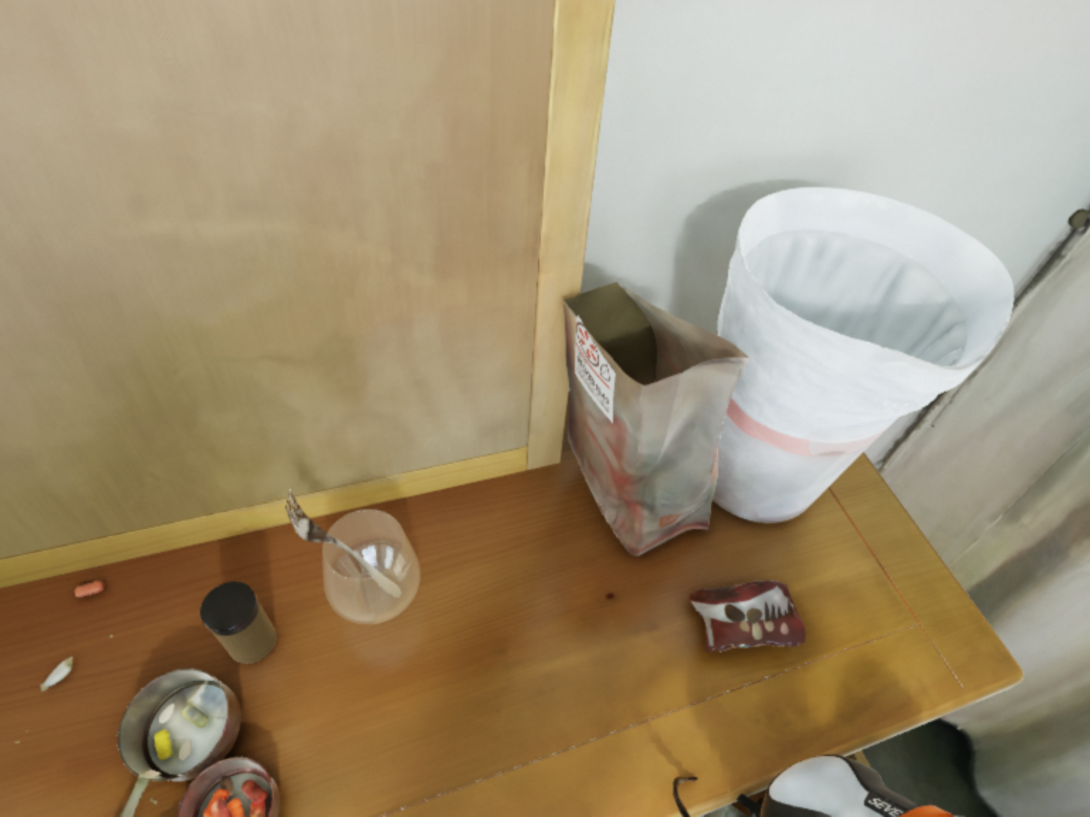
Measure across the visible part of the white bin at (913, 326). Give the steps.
Actual size ≈ 29.7 cm
Edges: (827, 486), (890, 198)
Apparent size = √((890 - 827)² + (486 - 198)²) = 295 px
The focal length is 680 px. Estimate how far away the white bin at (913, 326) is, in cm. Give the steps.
Distance from the camera = focal length · actual size / apparent size = 680 · 29.7 / 295 = 68.5 cm
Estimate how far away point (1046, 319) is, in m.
1.110
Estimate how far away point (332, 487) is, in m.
0.715
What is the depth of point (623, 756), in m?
0.623
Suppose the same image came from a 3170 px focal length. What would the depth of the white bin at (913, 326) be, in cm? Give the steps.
Distance from the camera = focal length · actual size / apparent size = 3170 · 29.7 / 295 = 319.1 cm
